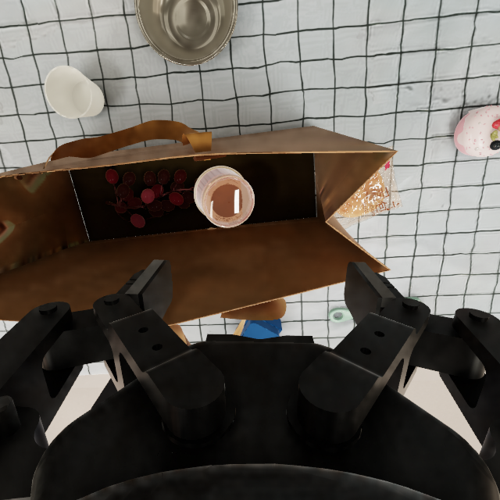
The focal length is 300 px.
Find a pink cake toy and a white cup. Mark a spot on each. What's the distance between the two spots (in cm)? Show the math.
Pink cake toy: pixel (491, 130), depth ~ 41.1 cm
White cup: pixel (62, 87), depth ~ 42.7 cm
Gap in the image plane ~ 59.7 cm
Depth gap = 42.7 - 41.1 = 1.6 cm
Straight-line distance = sqrt(gap in the image plane**2 + depth gap**2) = sqrt(59.7**2 + 1.6**2) = 59.7 cm
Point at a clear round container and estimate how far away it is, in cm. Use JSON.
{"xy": [216, 170], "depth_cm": 43.6}
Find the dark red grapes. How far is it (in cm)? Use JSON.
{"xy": [126, 195], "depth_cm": 46.1}
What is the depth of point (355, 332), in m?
0.079
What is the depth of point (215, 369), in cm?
6.2
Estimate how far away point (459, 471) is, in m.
0.052
